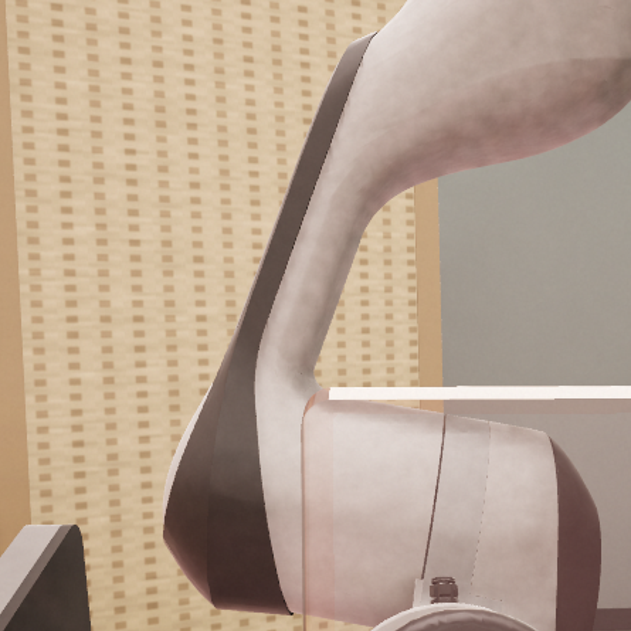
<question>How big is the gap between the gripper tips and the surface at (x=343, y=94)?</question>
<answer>roughly 12.9 inches</answer>
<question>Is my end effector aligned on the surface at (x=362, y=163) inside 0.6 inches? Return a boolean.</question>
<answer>false</answer>
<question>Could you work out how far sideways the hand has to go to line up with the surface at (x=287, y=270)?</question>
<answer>left by 1.2 inches</answer>
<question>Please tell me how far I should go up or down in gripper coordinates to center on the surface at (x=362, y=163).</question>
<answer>up by 1.5 inches</answer>
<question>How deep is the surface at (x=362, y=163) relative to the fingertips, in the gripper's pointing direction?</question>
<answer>roughly 12.2 inches</answer>
